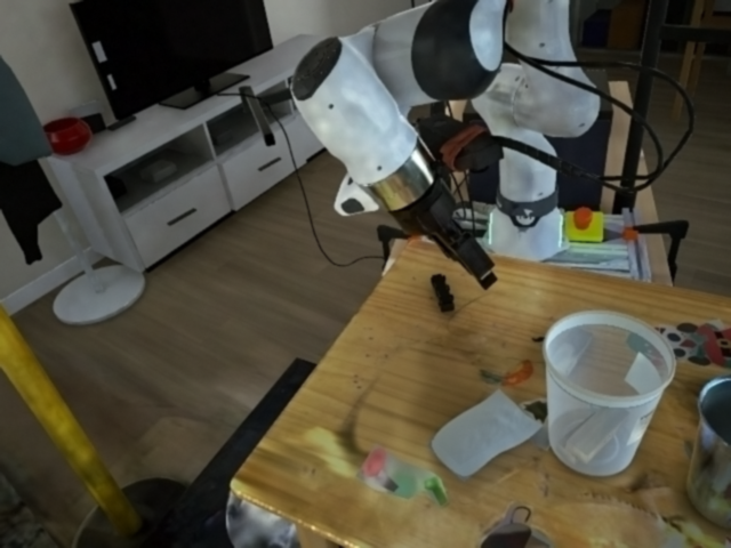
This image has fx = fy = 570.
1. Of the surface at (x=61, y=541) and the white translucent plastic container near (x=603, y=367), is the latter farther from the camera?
no
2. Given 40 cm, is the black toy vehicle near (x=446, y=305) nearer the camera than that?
no
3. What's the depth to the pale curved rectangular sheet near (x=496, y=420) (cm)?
62.1
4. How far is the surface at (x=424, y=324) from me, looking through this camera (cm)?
79.0
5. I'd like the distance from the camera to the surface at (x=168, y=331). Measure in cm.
231.8
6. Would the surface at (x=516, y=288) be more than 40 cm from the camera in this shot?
yes
